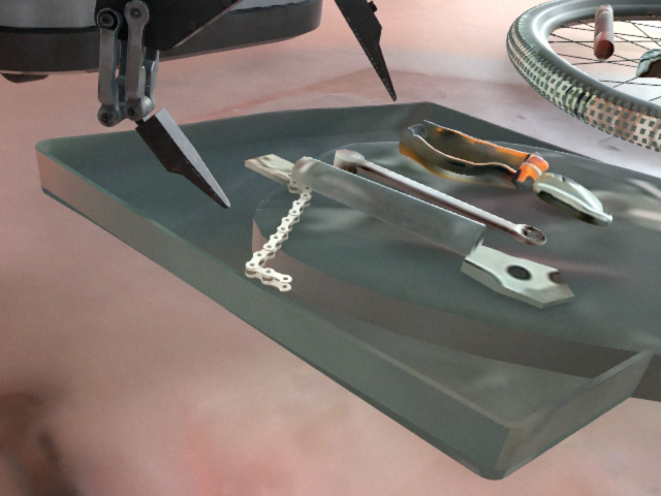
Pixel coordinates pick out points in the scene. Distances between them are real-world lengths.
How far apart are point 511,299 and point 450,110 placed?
14.88 inches

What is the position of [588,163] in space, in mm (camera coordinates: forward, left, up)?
(624, -259, 85)

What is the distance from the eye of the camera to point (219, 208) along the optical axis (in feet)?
1.802

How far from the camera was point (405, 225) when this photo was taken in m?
0.466

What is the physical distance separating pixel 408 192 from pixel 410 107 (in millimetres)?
235

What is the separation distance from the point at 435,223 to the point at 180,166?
210mm

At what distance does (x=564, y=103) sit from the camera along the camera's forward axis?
869 millimetres

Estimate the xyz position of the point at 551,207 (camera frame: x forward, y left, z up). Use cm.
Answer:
(53.8, -19.1, 3.5)

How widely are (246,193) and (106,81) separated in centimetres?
29.0

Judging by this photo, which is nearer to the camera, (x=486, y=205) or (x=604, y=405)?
(x=604, y=405)

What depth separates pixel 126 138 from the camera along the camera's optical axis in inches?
22.78

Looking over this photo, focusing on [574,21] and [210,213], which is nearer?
[210,213]

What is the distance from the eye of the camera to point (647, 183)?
23.57 inches

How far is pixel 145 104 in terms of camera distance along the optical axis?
0.989 feet

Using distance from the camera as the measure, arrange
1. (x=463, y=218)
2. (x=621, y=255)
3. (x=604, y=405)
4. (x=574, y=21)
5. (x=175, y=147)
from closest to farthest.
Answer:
1. (x=175, y=147)
2. (x=604, y=405)
3. (x=463, y=218)
4. (x=621, y=255)
5. (x=574, y=21)

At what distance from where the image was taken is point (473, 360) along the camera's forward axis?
416 mm

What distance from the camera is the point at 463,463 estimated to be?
1.166 ft

